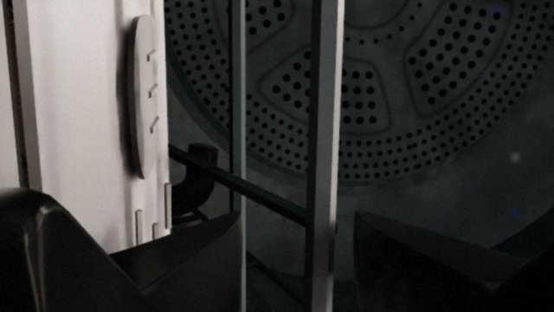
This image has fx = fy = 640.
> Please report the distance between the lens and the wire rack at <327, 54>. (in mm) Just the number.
106
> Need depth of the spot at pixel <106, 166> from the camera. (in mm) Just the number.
116
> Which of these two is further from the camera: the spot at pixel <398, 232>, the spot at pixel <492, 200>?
spot at pixel <492, 200>
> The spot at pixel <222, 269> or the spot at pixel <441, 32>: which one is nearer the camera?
spot at pixel <222, 269>
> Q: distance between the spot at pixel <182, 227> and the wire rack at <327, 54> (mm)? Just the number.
495
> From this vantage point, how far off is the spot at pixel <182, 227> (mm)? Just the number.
585
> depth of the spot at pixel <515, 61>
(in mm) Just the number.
594
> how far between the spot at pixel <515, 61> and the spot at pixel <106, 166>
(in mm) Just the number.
548
